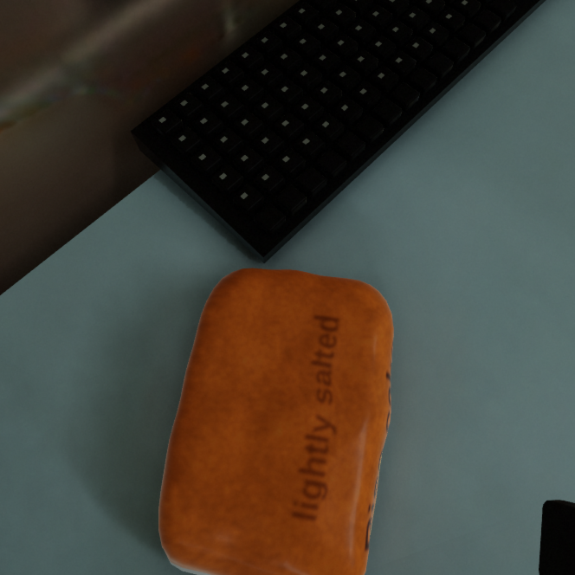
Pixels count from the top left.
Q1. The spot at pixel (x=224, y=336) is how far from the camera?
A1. 21.6 cm

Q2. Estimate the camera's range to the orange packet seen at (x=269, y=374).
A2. 21.0 cm

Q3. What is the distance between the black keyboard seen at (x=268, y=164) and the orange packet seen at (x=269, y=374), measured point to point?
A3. 15.7 cm

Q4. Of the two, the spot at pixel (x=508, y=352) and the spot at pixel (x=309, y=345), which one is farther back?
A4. the spot at pixel (x=508, y=352)

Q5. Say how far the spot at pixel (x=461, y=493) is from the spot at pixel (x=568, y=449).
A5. 6.6 cm

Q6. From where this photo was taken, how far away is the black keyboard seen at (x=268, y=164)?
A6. 31.2 cm

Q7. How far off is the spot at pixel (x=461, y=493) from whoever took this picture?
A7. 25.7 cm

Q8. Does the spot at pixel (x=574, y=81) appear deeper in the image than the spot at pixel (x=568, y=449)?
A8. yes

